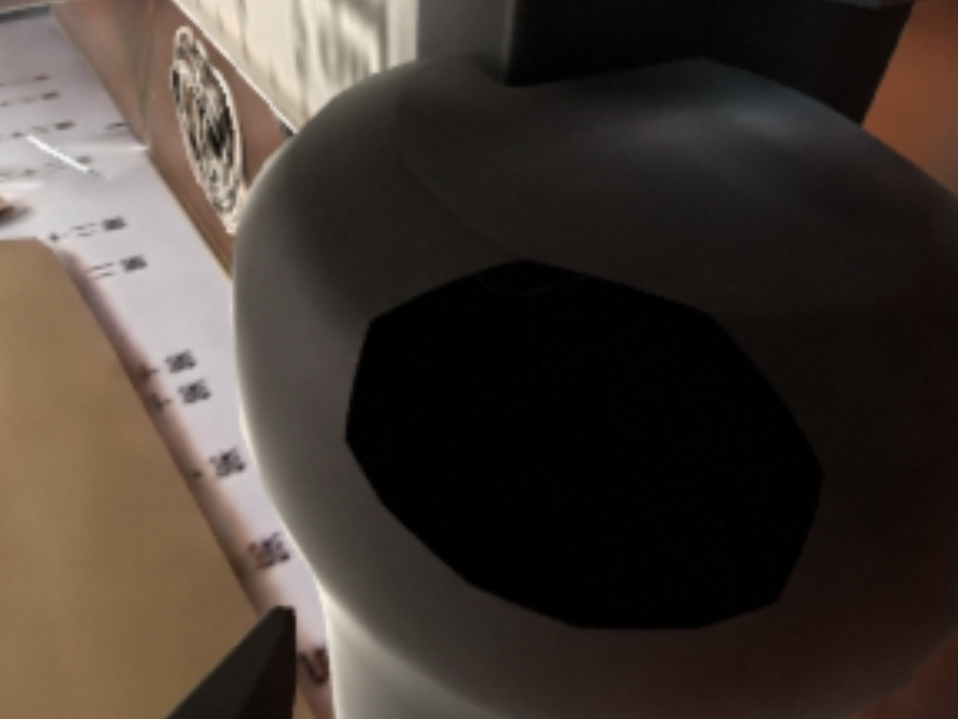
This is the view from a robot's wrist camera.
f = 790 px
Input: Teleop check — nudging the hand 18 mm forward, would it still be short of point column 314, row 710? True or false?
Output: True
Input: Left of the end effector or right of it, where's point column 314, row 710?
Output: left
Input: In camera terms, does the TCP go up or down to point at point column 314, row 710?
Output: down
